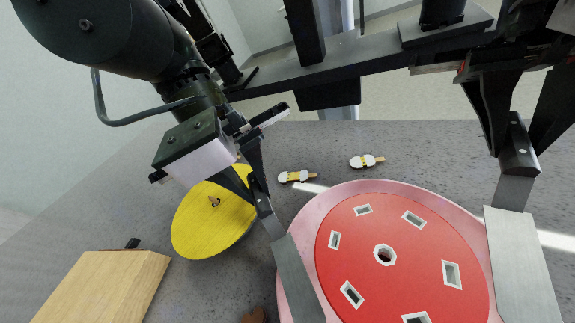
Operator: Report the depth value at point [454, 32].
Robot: Around 28.6 cm.
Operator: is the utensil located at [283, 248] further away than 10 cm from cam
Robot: yes
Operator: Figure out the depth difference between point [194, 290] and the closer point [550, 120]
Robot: by 12.5 cm
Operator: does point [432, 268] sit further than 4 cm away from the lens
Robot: yes
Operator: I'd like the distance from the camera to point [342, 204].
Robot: Maybe 15.8 cm.
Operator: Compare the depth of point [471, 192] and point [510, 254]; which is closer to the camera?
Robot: Point [510, 254] is the nearer one.
